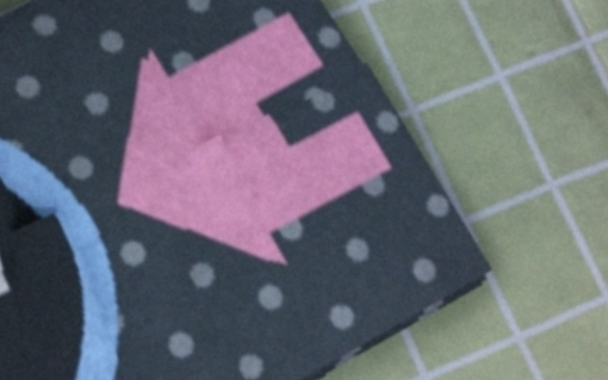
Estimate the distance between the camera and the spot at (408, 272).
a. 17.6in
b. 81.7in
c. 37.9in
a. 17.6in
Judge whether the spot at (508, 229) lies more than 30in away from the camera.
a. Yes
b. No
b. No
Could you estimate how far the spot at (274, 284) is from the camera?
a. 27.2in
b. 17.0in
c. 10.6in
b. 17.0in
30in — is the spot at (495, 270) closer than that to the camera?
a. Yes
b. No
a. Yes
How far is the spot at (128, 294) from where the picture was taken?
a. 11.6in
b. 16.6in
b. 16.6in
